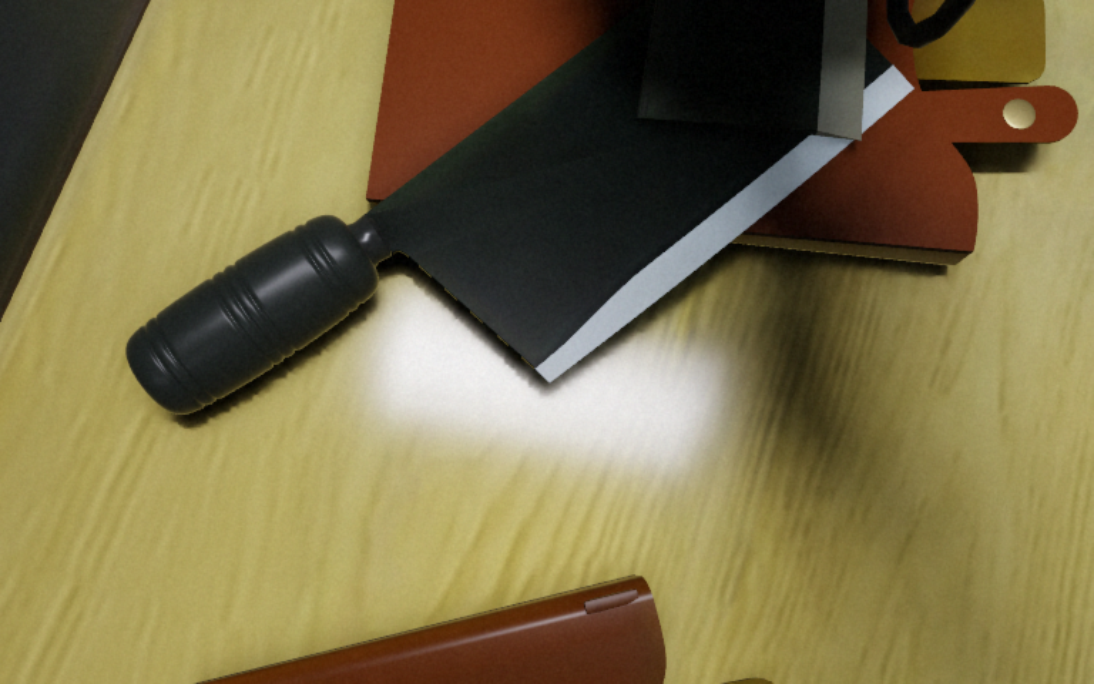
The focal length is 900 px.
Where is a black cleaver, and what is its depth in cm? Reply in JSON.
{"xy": [567, 198], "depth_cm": 33.4}
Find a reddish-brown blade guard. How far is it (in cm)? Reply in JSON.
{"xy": [873, 213], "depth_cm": 33.8}
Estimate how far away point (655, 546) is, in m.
0.33
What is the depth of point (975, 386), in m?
0.35
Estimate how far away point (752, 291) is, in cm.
35.4
